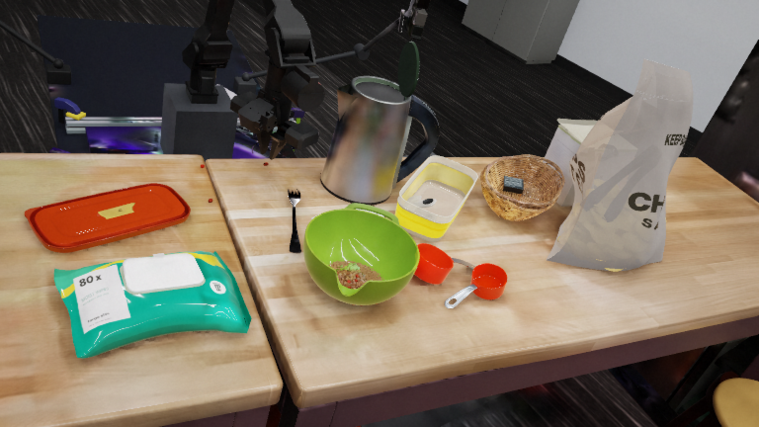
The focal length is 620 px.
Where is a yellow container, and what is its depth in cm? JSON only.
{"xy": [429, 224], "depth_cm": 116.9}
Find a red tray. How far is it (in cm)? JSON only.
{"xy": [65, 226], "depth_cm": 96.1}
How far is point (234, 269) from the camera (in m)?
0.998
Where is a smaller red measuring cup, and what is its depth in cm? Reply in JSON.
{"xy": [494, 285], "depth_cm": 111.5}
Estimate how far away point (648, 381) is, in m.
2.402
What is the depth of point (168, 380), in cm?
79.5
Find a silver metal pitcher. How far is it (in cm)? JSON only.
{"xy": [383, 111], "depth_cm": 115.0}
